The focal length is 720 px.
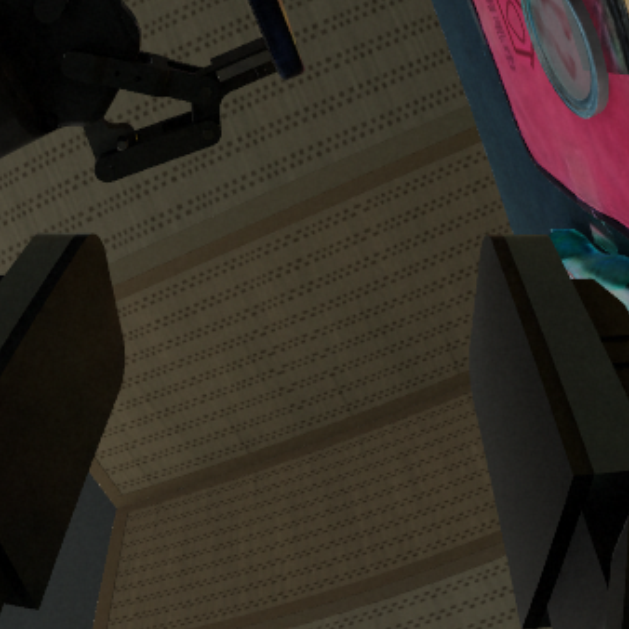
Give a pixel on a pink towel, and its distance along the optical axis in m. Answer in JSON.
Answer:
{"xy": [613, 164], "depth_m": 0.423}

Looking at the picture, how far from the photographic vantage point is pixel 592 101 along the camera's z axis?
38.8 cm

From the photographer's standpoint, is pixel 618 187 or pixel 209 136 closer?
pixel 209 136

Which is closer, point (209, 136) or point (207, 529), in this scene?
point (209, 136)

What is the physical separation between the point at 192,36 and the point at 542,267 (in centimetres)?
129.0

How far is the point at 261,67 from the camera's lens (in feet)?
0.98

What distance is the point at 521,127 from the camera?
2.010 ft

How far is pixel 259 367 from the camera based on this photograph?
4.720ft

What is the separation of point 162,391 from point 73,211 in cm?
40.8

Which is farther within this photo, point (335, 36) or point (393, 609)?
point (335, 36)

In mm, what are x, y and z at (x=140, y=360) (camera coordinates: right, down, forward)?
(-350, 96, 1418)

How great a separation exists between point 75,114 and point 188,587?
1.19 metres

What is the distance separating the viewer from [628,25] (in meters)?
0.31

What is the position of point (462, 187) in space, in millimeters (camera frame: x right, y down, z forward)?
(276, -235, 1299)

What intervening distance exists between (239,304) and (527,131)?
2.805 feet

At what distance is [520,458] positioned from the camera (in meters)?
0.06

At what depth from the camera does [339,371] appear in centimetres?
145.3

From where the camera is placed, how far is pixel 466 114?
49.00 inches
